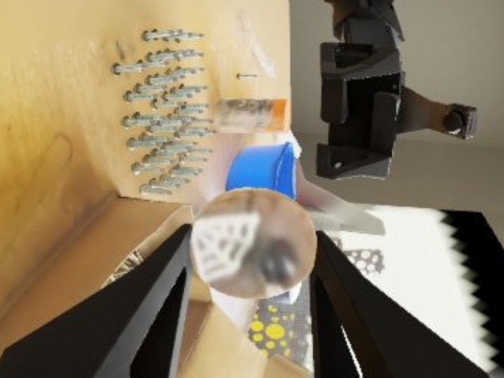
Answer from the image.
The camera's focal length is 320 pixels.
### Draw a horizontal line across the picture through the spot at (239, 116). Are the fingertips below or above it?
The fingertips appear below the spot at (239, 116) in the picture.

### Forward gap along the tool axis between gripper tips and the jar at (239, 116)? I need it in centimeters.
40.4 cm in the pointing direction.

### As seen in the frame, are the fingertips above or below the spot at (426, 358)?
In the frame, the fingertips are above the spot at (426, 358).

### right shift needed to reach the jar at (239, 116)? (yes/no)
no

